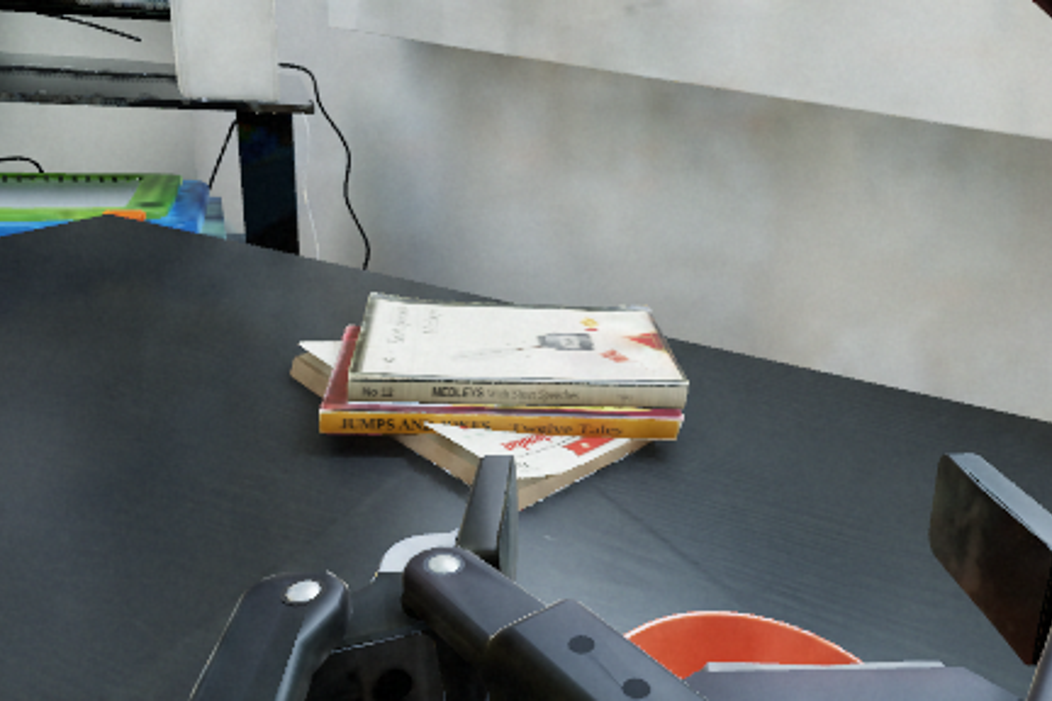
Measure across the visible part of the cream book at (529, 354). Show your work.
Physical span ≈ 17.6 cm
Endpoints: (355, 347), (676, 361)
Apparent span = √((676 - 355)² + (361 - 347)²) = 321 px
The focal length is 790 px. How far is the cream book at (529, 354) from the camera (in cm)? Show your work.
Depth = focal length × physical span / apparent span = 790 × 17.6 / 321 = 43.3 cm
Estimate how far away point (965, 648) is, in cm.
31.0
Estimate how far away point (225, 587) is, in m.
0.304
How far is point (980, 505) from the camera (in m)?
0.139
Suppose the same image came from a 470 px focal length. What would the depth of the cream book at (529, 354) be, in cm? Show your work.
Depth = focal length × physical span / apparent span = 470 × 17.6 / 321 = 25.8 cm
